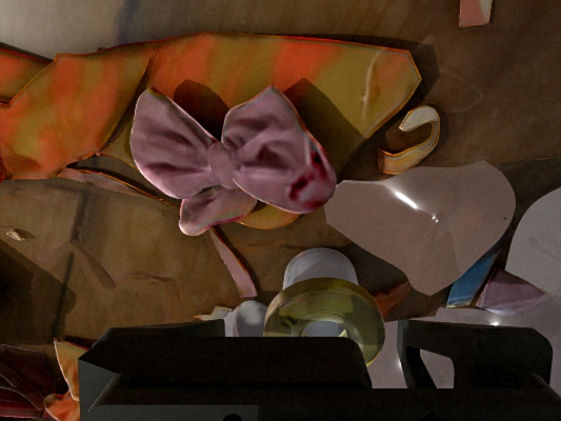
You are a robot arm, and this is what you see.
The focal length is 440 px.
Guess how far the curled offcut @ <404, 157> is from the lens.
Options: 443 mm | 203 mm
203 mm
Figure out whether the surface at <487, 328> or the surface at <457, 159> is nearer the camera.
Options: the surface at <457, 159> | the surface at <487, 328>
the surface at <487, 328>
the depth at the pink fabric bow @ <263, 151>?
Options: 23 mm | 90 mm | 180 mm | 45 mm
180 mm
How far away does the surface at <351, 416> sit from the point where this was shot?
Options: 142 mm | 88 mm
88 mm
How much distance separates the camera from the surface at <192, 69>?
Options: 190 mm | 740 mm | 375 mm
190 mm
